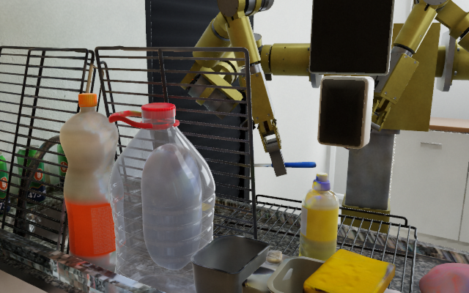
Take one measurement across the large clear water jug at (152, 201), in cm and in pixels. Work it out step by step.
Actual size ≈ 15.8 cm
Opposite edges: (109, 201), (215, 201)
Apparent size = 215 − 109 = 106 px
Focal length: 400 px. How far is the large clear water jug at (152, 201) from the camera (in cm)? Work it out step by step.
Depth = focal length × actual size / apparent size = 400 × 15.8 / 106 = 59.6 cm
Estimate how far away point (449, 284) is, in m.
0.647
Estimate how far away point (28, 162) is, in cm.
106.3
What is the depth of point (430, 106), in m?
1.098
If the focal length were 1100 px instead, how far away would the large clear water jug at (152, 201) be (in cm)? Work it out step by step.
Depth = focal length × actual size / apparent size = 1100 × 15.8 / 106 = 164.0 cm
